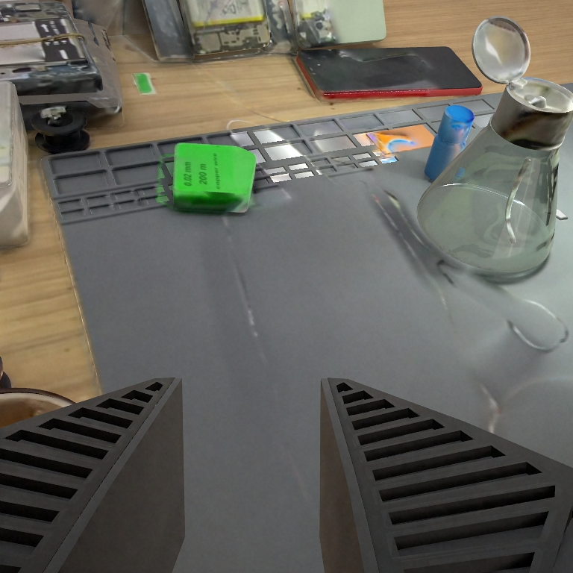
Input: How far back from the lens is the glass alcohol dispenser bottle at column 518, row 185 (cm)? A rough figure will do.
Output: Approx. 31 centimetres.
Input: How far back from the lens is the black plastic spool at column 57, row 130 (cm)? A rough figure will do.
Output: Approx. 37 centimetres.
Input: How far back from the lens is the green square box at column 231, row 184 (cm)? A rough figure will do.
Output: Approx. 34 centimetres.
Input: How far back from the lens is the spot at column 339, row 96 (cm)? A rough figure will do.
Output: Approx. 45 centimetres.
